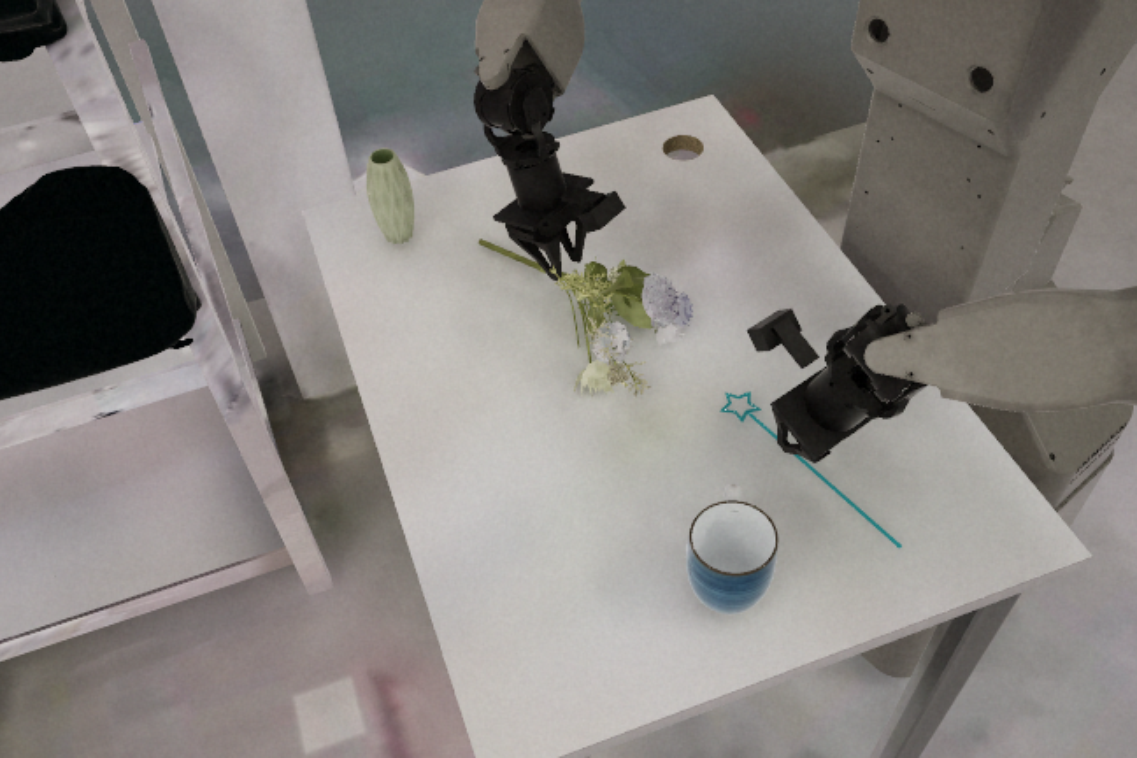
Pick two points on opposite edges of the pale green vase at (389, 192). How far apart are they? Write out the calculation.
Real span ≈ 12.6 cm
Edges: (378, 149), (402, 243)
Span in the image = √((402 − 378)² + (243 − 149)²) = 97 px
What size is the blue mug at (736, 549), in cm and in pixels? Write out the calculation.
Real span ≈ 9.7 cm
Edges: (693, 591), (770, 518)
Span in the image = √((770 − 693)² + (591 − 518)²) = 106 px
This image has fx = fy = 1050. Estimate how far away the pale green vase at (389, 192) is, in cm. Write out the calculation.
Distance = focal length × real span ÷ span in the image = 1050 × 12.6 ÷ 97 = 136.4 cm
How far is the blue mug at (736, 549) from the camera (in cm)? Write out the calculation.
Distance = focal length × real span ÷ span in the image = 1050 × 9.7 ÷ 106 = 96.1 cm
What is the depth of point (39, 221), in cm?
113.2
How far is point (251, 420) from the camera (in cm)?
150.8
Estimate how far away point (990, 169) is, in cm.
111.3
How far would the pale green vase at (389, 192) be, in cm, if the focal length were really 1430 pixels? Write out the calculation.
Distance = focal length × real span ÷ span in the image = 1430 × 12.6 ÷ 97 = 185.8 cm
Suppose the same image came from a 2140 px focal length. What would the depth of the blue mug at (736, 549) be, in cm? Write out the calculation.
Distance = focal length × real span ÷ span in the image = 2140 × 9.7 ÷ 106 = 195.8 cm
